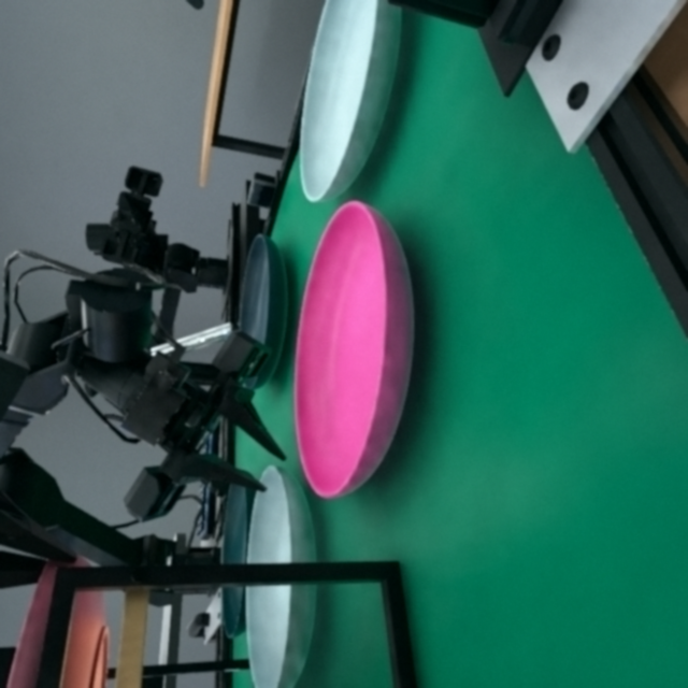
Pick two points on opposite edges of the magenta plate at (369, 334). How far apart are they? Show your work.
Physical size: about 18.8 cm
Edge pixels: (338, 496), (370, 206)
Size in the image = sqrt((370 - 338)^2 + (496 - 206)^2) = 292 px
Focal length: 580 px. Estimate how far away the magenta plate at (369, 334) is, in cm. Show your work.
Depth = focal length * physical size / size in the image = 580 * 18.8 / 292 = 37.3 cm
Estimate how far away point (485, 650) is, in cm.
24.4
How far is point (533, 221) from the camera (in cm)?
24.1
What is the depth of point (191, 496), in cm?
93.1
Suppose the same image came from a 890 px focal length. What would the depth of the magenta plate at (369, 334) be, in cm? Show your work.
Depth = focal length * physical size / size in the image = 890 * 18.8 / 292 = 57.3 cm
